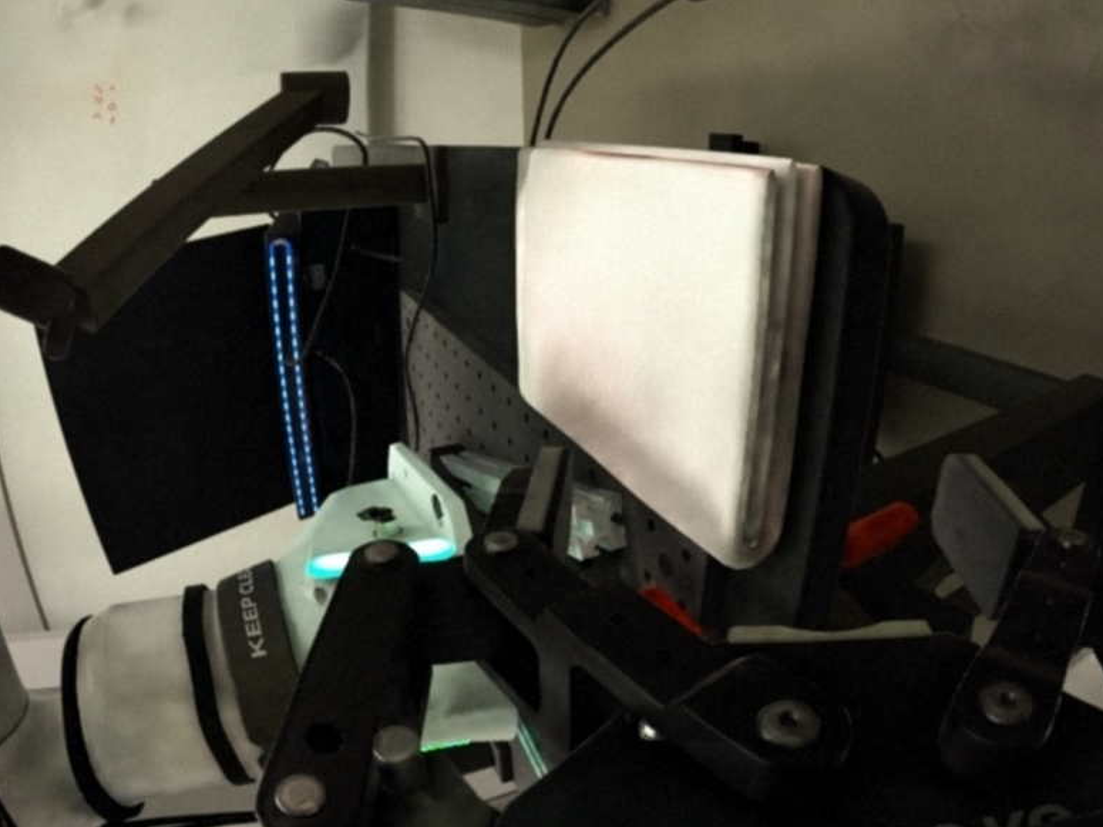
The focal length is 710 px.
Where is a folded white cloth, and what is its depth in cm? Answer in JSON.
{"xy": [719, 289], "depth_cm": 20.4}
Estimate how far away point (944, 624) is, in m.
0.25
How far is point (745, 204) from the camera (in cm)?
19.0
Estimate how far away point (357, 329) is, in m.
0.70
